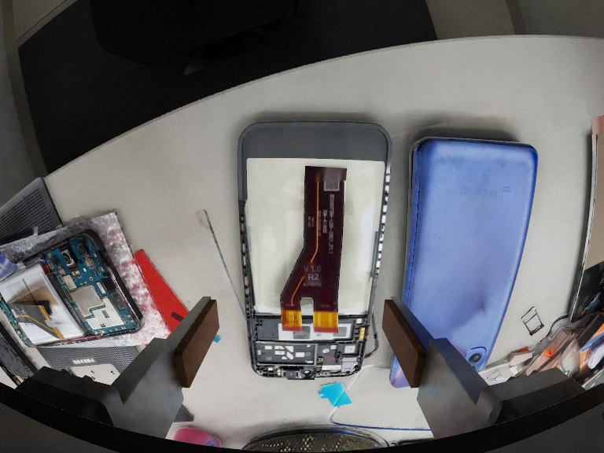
<question>Horizontal alignment with the red flat sheet at x=152, y=280 requires moving which way, left or right?
[a] left
[b] right</question>
<answer>[a] left</answer>
<question>how far sideways is the blue phone at x=465, y=297 from the tool tip
[a] right 0.094 m
[b] left 0.094 m</question>
<answer>[a] right 0.094 m</answer>
<question>Give me the side offset to the black square screw mat at x=14, y=216, measured from the fingertips.
[a] right 0.208 m
[b] left 0.208 m</question>
<answer>[b] left 0.208 m</answer>
<question>How far ahead along the tool axis is the blue phone at x=465, y=297 from the TCP?
[a] 0.021 m
[b] 0.010 m
[c] 0.090 m
[d] 0.043 m</question>
<answer>[a] 0.021 m</answer>
<question>In the approach direction, what's the distance between the fingertips and the opened phone at x=89, y=307?
[a] 0.055 m
[b] 0.101 m
[c] 0.030 m
[d] 0.016 m</question>
<answer>[c] 0.030 m</answer>
<question>Is the opened phone at x=89, y=307 sitting left or right of the fingertips?
[a] right
[b] left</question>
<answer>[b] left</answer>
